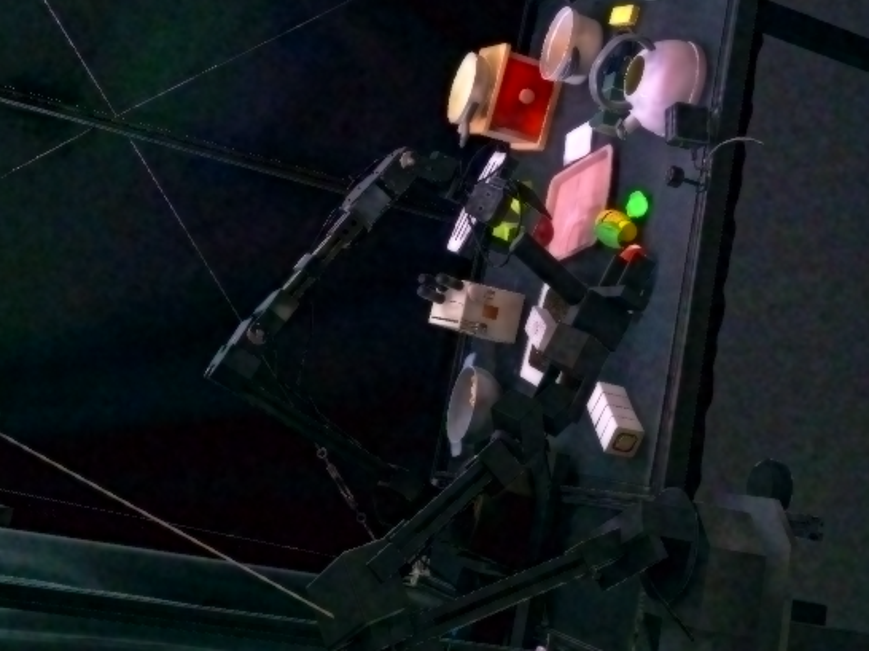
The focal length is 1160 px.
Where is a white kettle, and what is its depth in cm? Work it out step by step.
Position in the image: (662, 78)
Edges: (588, 86), (705, 86)
Size in pixels = 705 - 588 = 117 px
Physical size ≈ 14.3 cm
Depth = focal length · physical size / size in pixels = 1160 · 14.3 / 117 = 141.8 cm
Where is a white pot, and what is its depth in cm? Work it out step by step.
Position in the image: (572, 66)
Edges: (555, 79), (587, 16)
Size in pixels = √((587 - 555)² + (79 - 16)²) = 71 px
Physical size ≈ 11.0 cm
Depth = focal length · physical size / size in pixels = 1160 · 11.0 / 71 = 179.7 cm
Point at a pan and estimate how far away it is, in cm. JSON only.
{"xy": [462, 102], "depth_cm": 195.6}
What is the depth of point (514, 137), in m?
1.89
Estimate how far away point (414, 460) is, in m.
1.92
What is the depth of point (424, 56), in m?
2.05
